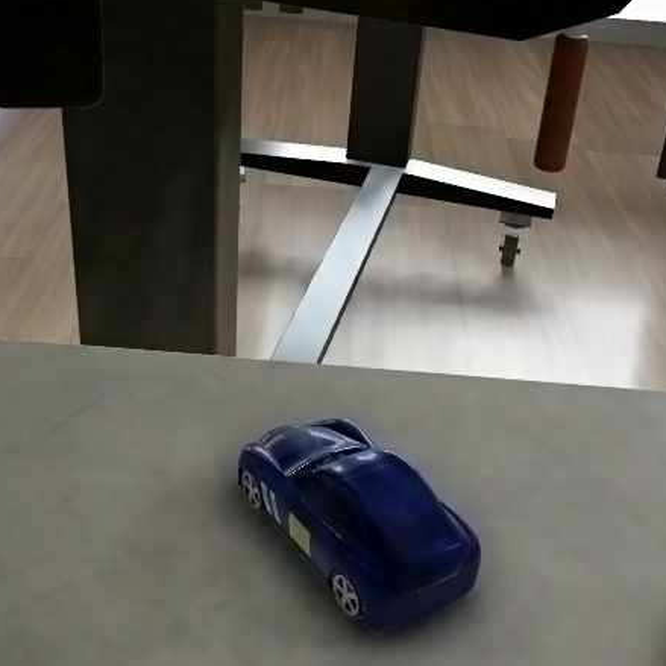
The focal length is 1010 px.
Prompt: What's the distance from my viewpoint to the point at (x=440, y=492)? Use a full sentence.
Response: The z-distance from the camera to the point at (x=440, y=492) is 26.1 cm.

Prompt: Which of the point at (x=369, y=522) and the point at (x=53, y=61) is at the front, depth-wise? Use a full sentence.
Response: The point at (x=369, y=522) and the point at (x=53, y=61) differ in depth, and the closer of them is the point at (x=53, y=61).

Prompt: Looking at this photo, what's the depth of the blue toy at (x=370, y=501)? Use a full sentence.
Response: From where the picture was taken, the blue toy at (x=370, y=501) is about 21.8 cm away.

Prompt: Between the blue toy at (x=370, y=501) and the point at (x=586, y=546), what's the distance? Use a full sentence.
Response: Measured in 3D, the distance from the blue toy at (x=370, y=501) to the point at (x=586, y=546) is 6.3 cm.

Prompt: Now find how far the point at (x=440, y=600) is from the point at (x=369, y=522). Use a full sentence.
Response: A straight line from the point at (x=369, y=522) to the point at (x=440, y=600) would be 2.5 cm long.

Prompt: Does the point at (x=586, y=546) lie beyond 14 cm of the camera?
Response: Yep.

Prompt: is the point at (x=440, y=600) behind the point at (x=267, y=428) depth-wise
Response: Nope.

